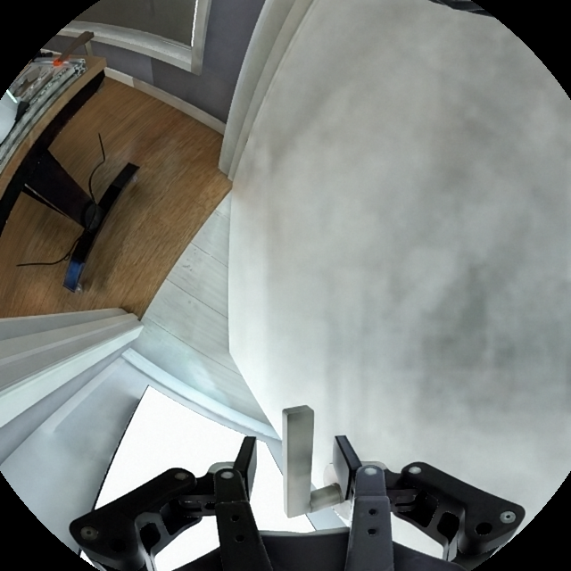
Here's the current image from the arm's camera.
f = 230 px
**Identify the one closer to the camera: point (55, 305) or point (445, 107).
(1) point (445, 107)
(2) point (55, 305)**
(1)

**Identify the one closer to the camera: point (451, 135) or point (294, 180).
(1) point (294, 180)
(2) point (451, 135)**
(2)

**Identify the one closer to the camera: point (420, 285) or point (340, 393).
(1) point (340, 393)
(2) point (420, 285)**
(2)

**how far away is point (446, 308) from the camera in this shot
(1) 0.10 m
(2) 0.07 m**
(1)

